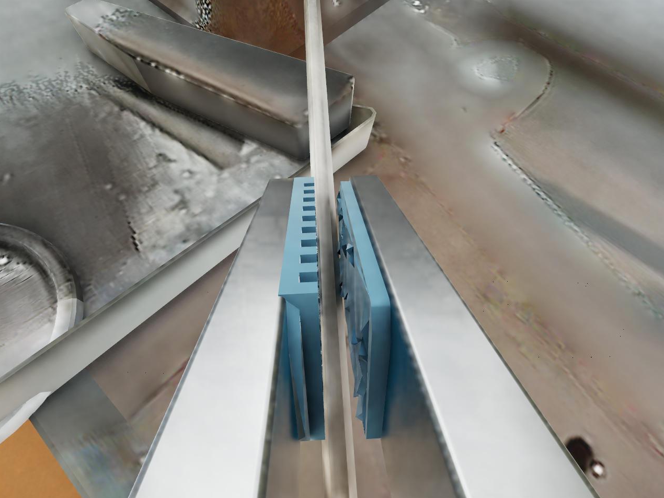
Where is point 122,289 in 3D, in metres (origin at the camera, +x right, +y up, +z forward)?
(-0.078, -0.015, 0.130)

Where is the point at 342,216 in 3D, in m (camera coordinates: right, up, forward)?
(0.002, 0.006, 0.061)

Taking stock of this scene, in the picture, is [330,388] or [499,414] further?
[330,388]

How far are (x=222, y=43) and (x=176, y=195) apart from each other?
7.6 centimetres

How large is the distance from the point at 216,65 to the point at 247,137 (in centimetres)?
3.3

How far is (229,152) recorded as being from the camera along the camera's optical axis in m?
0.17

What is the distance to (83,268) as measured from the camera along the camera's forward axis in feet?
0.43

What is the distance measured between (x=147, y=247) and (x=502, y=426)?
0.475 ft

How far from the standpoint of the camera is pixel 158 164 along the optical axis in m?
0.16

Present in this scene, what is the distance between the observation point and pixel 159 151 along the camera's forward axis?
162mm

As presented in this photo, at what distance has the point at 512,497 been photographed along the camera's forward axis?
1.9 cm

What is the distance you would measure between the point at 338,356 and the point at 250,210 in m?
0.08

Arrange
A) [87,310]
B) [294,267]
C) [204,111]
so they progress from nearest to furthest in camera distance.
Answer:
1. [294,267]
2. [87,310]
3. [204,111]

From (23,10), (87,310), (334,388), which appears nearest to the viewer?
(334,388)

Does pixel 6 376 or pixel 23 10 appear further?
pixel 23 10

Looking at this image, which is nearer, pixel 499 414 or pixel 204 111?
pixel 499 414

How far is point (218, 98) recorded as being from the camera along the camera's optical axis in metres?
0.15

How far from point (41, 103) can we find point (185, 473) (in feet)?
0.71

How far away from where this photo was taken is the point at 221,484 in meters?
0.02

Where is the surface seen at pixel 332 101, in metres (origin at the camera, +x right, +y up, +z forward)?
(0.000, 0.064, 0.151)

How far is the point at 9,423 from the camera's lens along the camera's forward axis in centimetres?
10.4

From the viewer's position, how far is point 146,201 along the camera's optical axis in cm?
14.9
